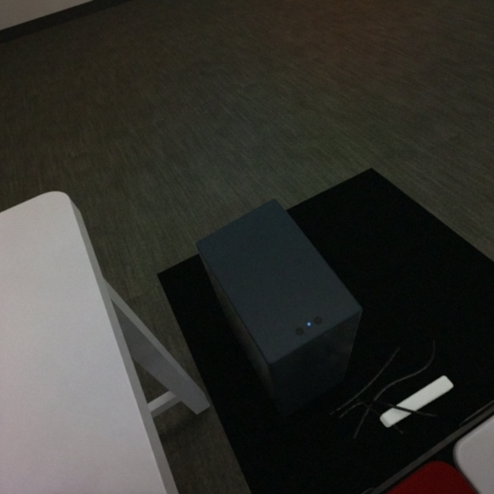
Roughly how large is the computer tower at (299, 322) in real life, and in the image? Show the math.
Actual span ~ 48.1 cm
Endpoints: (239, 217), (335, 385)
Span in the image = sqrt((335 - 239)**2 + (385 - 217)**2) = 193 px
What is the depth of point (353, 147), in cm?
149.6
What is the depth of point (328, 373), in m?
0.780
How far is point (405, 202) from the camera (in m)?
1.263
